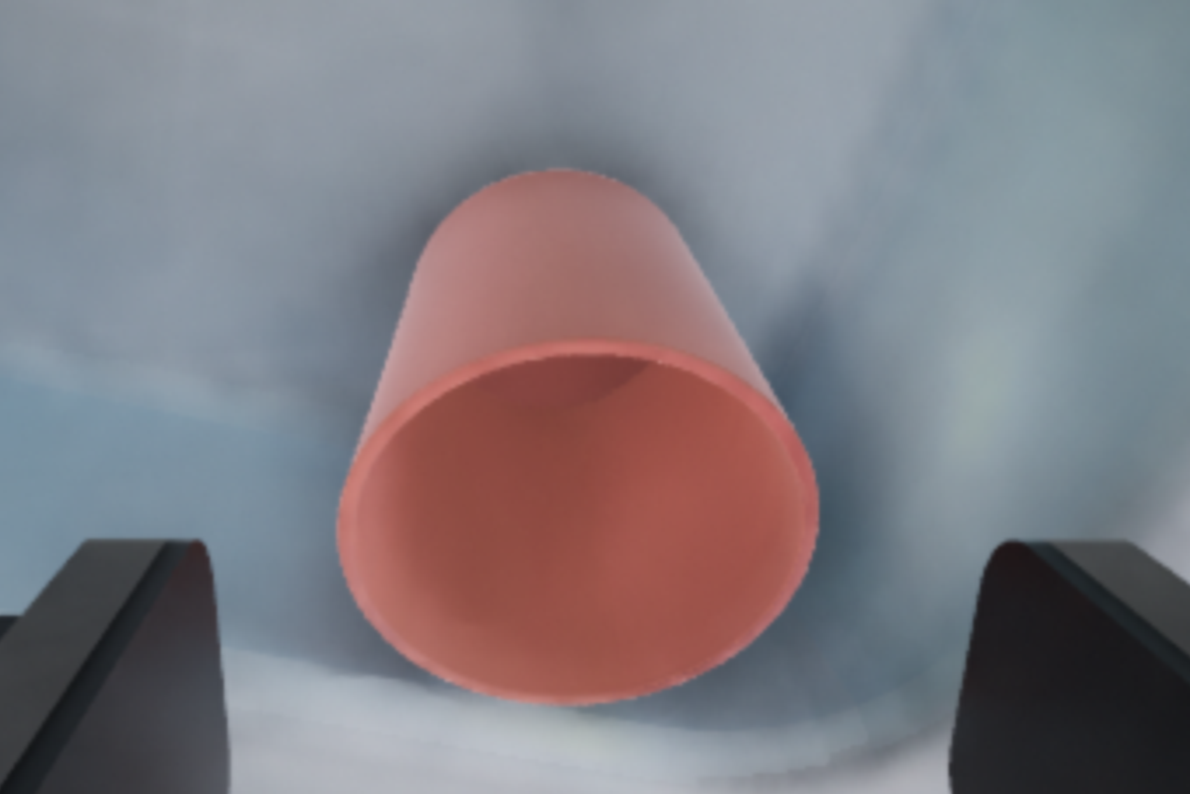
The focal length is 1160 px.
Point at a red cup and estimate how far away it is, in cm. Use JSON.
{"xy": [663, 487], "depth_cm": 13.3}
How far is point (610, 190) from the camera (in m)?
0.125
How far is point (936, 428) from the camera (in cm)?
12.1
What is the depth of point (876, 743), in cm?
12.0
